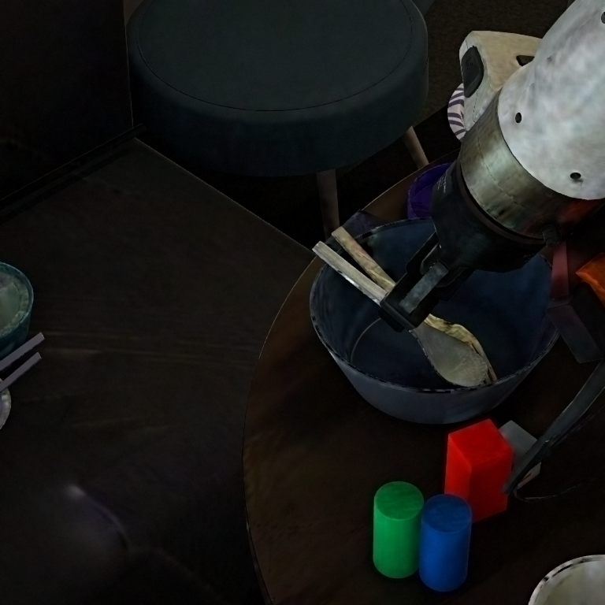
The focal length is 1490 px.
1. Estimate the true distance between the blue cylinder at (447, 541) and the green cylinder at (394, 522). Tell me briefly.
Close to 3.3cm.
2. Guess how far the blue cylinder at (447, 541) is from the lens. Tell me briefly.
I'd estimate 88.3cm.
3. Range to the green cylinder at (394, 522)? Tell me briefly.
I'd say 88.8cm.
4. Between point (228, 302) and the spoon at (449, 360), what's closest to the camera? Tell me briefly.
The spoon at (449, 360) is closest.
